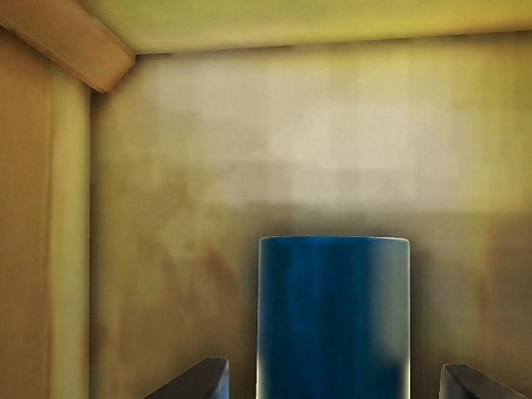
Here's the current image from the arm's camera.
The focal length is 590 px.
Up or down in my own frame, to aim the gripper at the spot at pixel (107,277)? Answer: up
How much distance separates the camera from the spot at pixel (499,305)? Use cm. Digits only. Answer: 12.7
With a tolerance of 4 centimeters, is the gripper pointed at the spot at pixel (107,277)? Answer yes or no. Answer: No
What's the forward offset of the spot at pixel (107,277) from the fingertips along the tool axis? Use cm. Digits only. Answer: 2.9
